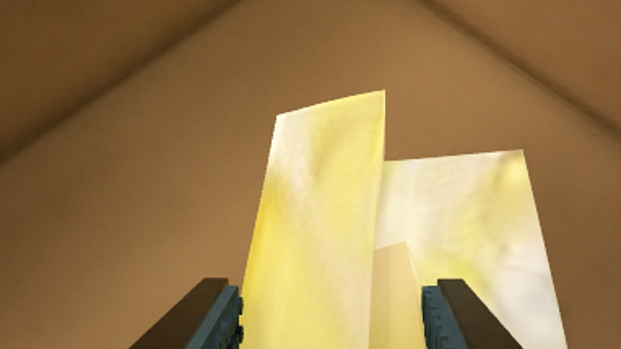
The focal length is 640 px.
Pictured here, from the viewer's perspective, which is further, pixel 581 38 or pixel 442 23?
pixel 442 23

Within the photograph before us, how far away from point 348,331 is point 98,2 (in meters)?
0.23

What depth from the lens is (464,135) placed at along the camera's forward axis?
302 millimetres

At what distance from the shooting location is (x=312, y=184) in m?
0.14

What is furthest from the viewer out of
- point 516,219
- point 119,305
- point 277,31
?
point 277,31

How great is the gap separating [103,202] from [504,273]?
206mm

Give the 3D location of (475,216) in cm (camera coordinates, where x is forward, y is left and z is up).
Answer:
(13.9, -3.6, -0.9)

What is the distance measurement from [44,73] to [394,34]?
0.17m

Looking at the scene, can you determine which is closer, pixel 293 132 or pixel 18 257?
pixel 293 132

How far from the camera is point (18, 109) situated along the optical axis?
290mm

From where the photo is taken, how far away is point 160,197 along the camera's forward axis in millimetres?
289

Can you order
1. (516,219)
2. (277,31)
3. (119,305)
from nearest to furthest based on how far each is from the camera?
(516,219), (119,305), (277,31)

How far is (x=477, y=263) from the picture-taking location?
0.13 m

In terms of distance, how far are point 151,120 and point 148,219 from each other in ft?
0.17

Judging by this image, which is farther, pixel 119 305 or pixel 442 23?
pixel 442 23

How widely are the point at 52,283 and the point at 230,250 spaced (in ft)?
0.24

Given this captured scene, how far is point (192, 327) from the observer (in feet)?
0.31

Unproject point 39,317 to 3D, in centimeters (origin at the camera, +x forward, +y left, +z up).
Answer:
(26.5, 10.7, -5.7)

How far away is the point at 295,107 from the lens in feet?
1.02

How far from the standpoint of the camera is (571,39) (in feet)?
0.93

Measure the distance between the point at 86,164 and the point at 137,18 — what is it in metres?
0.07

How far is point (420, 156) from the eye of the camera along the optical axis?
29.7 cm

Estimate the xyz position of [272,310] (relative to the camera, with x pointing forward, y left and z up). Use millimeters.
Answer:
(120, 7, -25)
